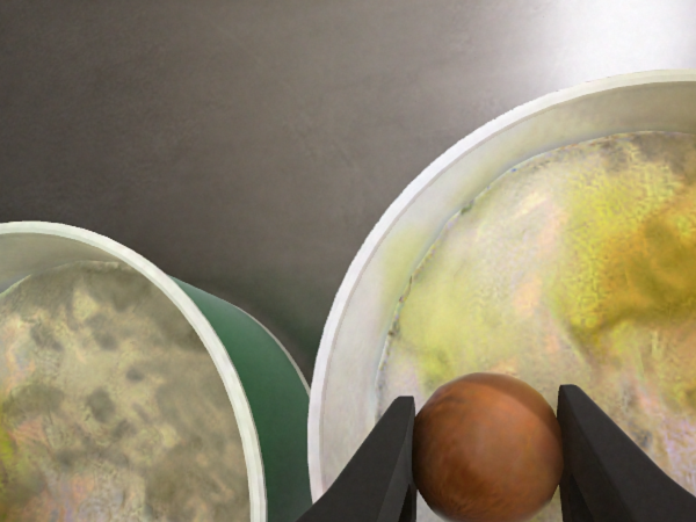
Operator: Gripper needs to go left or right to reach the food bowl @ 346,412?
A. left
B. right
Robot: A
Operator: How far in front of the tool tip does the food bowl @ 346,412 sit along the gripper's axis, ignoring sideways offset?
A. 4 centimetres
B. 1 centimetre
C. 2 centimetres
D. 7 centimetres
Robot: A
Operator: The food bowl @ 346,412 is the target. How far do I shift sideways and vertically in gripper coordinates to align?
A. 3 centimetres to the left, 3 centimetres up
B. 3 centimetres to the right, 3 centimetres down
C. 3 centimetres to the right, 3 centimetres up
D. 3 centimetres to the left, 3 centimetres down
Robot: D
